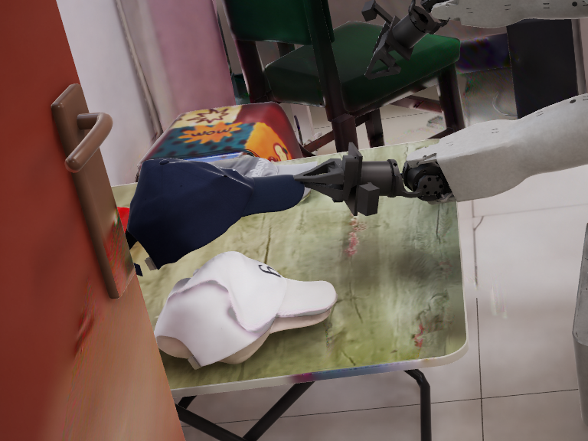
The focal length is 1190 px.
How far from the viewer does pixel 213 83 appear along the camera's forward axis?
3115 millimetres

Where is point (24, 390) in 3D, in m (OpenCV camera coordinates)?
(-0.263, 0.166, 1.161)

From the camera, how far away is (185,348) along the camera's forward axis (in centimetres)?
179.6

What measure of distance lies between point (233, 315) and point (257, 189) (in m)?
0.21

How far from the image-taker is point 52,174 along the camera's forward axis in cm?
126.5

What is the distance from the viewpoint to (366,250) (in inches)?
81.12

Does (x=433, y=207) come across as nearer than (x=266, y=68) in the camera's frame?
Yes

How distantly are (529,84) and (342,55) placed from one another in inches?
24.28

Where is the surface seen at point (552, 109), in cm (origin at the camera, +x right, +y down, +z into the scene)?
(39.5, -17.0, 182.0)

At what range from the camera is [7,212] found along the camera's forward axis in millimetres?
1162

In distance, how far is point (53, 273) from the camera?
1.25m

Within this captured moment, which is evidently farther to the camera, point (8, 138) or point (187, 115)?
point (187, 115)

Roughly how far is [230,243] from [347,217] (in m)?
0.22

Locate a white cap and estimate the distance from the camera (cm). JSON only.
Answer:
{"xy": [243, 291], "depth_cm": 179.3}

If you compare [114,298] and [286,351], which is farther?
[286,351]

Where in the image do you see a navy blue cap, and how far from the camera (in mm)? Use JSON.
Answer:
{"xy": [174, 204], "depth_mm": 1788}

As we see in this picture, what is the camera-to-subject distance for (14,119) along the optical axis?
119.6 cm

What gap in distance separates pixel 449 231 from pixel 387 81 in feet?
3.32

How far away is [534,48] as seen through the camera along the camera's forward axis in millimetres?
3359
